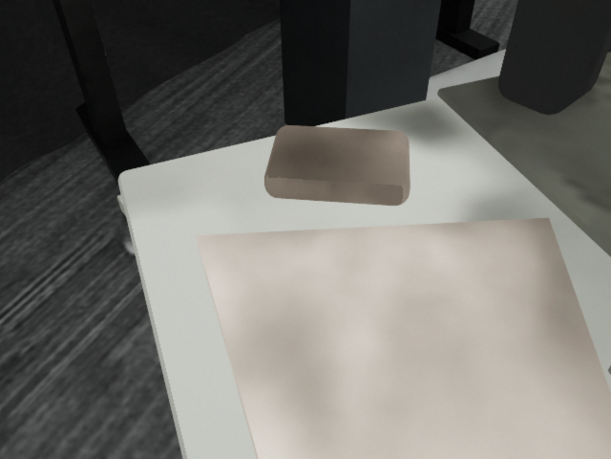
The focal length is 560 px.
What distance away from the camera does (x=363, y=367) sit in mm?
137

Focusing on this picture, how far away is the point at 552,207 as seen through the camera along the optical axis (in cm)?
19.1

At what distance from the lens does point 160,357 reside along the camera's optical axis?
0.15m

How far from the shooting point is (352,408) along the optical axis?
12.9 centimetres

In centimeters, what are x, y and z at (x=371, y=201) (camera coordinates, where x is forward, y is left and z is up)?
(18.8, -2.2, 0.9)

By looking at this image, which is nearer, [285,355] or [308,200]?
[285,355]

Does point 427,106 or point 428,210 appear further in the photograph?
point 427,106

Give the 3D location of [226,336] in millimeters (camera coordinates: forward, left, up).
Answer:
(144, 20, -28)

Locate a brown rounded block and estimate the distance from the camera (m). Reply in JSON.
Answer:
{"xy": [320, 171], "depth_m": 0.188}

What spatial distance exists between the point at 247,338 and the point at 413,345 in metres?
0.04

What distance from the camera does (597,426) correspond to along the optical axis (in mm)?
125

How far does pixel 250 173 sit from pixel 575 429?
0.432ft

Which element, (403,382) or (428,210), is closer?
(403,382)

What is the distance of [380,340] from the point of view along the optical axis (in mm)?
142

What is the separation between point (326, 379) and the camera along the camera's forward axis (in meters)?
0.13

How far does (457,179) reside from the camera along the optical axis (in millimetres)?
203
